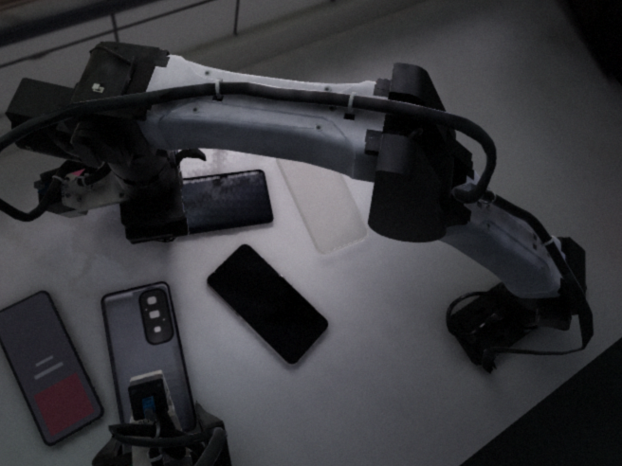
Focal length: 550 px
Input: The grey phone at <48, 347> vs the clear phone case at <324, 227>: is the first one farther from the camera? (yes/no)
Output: No.
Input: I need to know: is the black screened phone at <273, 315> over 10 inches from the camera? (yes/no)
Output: Yes.
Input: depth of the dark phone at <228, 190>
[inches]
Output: 27.1 inches.
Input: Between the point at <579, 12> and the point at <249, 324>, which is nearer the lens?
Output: The point at <249, 324>.
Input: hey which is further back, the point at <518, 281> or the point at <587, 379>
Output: The point at <587, 379>.
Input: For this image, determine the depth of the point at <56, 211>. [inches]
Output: 22.7 inches.
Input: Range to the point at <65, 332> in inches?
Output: 23.7 inches.
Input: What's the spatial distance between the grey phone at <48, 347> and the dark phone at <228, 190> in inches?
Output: 10.6 inches.
